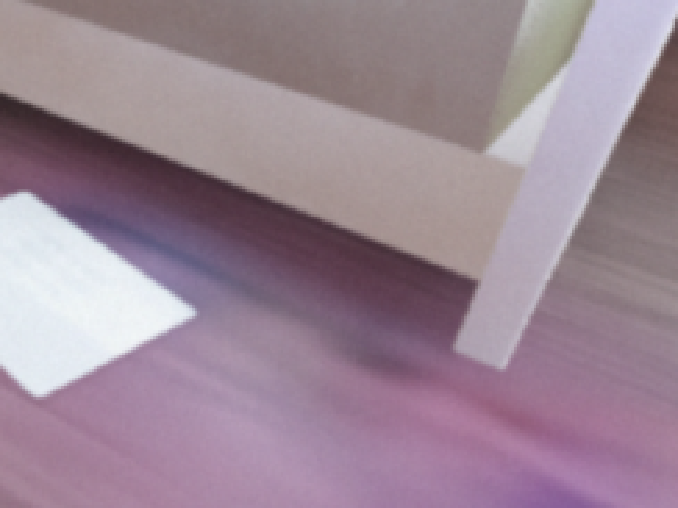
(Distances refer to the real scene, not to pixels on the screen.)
Q: I'm wondering how far the spot at [137, 345] is from the spot at [120, 315]. Round it. Spell it out.
A: five centimetres
Q: Is the spot at [48, 387] set back farther from the camera than the spot at [112, 301]?
A: no
Q: Can you measure the spot at [26, 295] to the spot at [68, 287]? Round it. Spell it out.
A: five centimetres
